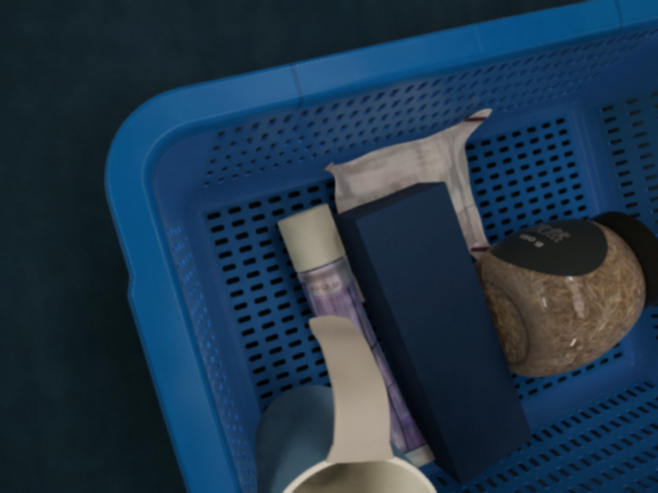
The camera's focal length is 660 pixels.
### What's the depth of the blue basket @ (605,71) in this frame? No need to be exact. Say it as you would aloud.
Forty centimetres.

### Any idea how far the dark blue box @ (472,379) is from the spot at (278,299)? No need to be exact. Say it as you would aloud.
Twelve centimetres.

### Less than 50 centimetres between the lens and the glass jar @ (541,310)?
Yes.

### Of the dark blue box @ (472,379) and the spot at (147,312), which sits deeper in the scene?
The dark blue box @ (472,379).

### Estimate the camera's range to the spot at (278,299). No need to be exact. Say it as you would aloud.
Thirty-seven centimetres.

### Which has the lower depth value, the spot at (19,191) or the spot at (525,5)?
The spot at (19,191).

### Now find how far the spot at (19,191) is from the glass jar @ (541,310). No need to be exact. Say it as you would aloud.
Twenty-seven centimetres.

